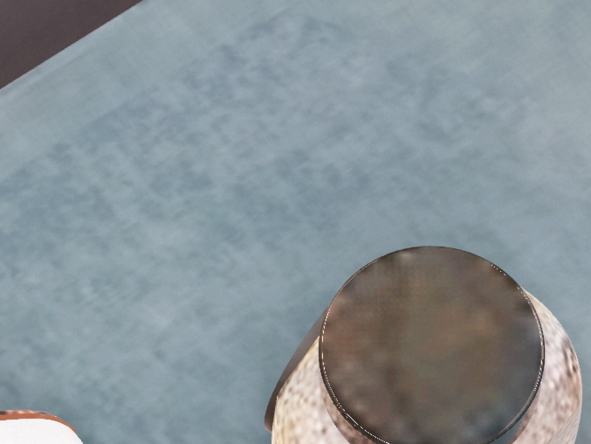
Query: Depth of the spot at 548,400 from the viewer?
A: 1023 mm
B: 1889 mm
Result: A
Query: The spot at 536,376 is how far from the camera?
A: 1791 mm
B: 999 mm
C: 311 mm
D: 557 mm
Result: B
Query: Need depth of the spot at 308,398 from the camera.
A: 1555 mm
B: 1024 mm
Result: B
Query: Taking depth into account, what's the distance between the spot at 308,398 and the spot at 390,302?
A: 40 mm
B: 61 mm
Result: A
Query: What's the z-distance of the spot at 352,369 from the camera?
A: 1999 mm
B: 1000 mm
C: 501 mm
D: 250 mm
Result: B
